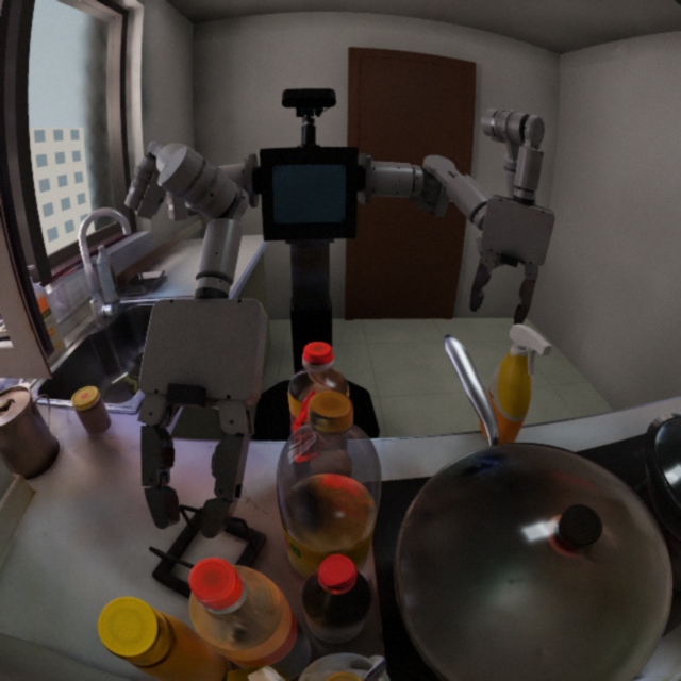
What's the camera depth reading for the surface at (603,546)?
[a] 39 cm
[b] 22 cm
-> [b] 22 cm
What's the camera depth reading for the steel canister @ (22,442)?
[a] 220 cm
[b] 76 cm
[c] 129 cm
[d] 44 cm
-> [d] 44 cm
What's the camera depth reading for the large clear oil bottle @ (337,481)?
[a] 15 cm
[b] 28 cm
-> [b] 28 cm
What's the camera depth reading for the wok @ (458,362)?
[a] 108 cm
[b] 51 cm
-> [b] 51 cm
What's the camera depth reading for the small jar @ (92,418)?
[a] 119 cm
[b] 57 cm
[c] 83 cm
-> [b] 57 cm
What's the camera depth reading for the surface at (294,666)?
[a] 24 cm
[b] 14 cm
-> [a] 24 cm
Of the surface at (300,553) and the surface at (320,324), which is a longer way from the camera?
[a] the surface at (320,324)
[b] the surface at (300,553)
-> [a] the surface at (320,324)
